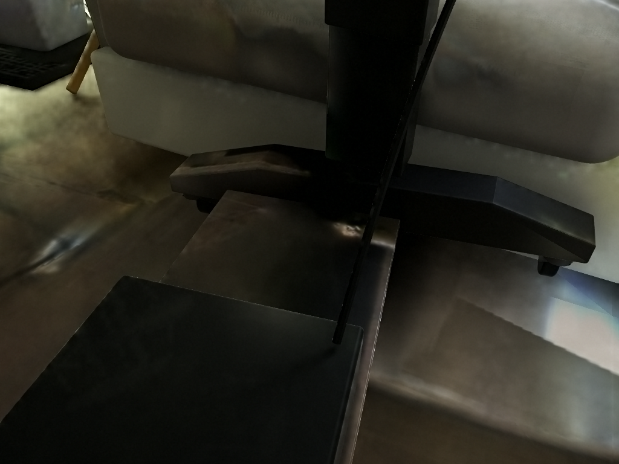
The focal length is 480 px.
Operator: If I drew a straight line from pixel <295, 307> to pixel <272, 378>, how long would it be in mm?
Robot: ~183mm.
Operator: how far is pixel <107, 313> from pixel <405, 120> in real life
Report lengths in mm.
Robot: ~306mm.
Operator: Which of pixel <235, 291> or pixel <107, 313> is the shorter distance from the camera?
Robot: Pixel <107, 313>.
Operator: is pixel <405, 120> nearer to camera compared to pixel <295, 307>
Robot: Yep.
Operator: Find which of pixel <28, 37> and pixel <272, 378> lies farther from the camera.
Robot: Pixel <28, 37>.
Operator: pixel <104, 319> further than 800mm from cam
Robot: Nope.
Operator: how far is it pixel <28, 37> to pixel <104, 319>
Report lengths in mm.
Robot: ~1615mm.
